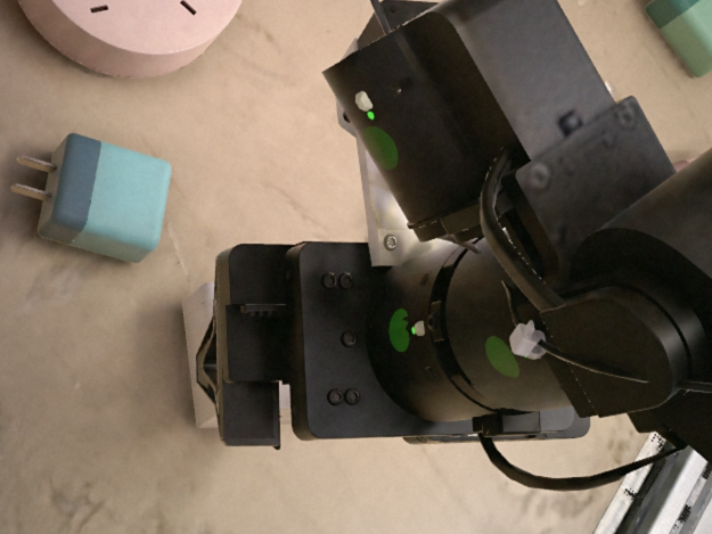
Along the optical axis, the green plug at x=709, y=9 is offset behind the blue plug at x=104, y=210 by 18 cm.
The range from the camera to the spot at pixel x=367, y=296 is 62 cm.
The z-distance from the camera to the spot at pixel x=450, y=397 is 59 cm.
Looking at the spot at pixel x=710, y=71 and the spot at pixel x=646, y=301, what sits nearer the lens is the spot at pixel x=646, y=301.
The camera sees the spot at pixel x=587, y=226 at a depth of 51 cm.
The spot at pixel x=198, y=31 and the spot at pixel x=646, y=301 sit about 38 cm from each other.
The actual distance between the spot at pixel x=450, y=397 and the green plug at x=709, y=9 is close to 41 cm.
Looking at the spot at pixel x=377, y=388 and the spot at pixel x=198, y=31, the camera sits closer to the spot at pixel x=377, y=388.
